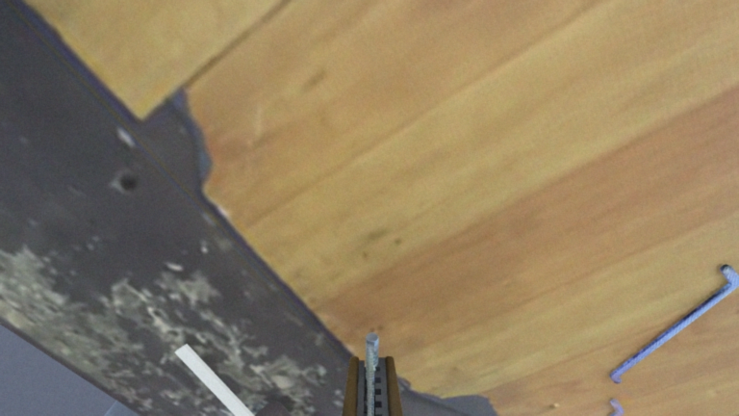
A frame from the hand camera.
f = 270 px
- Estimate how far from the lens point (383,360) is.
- 4.0 inches.
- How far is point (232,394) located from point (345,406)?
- 3.5 inches.
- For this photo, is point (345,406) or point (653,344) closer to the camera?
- Point (345,406).
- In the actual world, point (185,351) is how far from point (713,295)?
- 10.0 inches.
